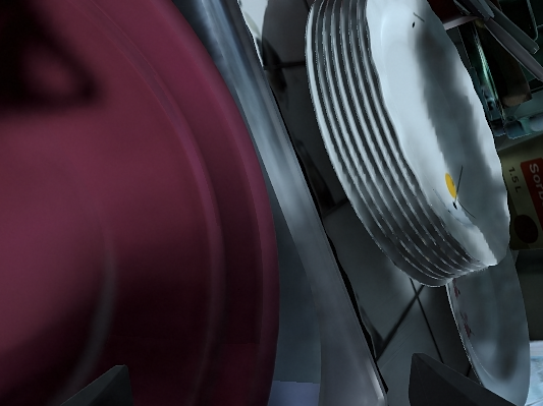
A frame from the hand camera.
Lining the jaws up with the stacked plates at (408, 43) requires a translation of 0.12 meters right and 0.08 meters up.
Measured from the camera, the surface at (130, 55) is 0.24 meters away.
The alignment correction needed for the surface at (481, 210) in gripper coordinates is 0.18 meters right and 0.05 meters down.
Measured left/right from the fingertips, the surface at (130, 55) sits 0.07 meters left.
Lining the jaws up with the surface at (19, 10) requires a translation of 0.12 meters left and 0.10 meters up.
